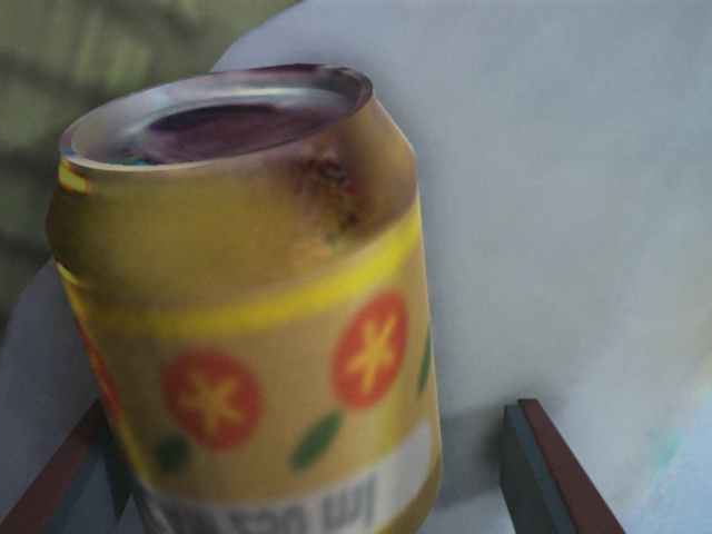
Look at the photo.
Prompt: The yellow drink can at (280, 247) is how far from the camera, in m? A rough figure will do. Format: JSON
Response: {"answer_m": 0.13}

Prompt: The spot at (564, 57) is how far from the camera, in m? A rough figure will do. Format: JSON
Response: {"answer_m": 0.16}

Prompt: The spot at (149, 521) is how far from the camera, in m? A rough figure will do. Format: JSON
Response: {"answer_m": 0.17}

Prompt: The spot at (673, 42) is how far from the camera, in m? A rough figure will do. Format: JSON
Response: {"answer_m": 0.16}

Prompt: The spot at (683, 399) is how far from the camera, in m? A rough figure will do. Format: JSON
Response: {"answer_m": 0.20}

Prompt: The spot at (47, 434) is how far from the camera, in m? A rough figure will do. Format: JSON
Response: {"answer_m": 0.20}

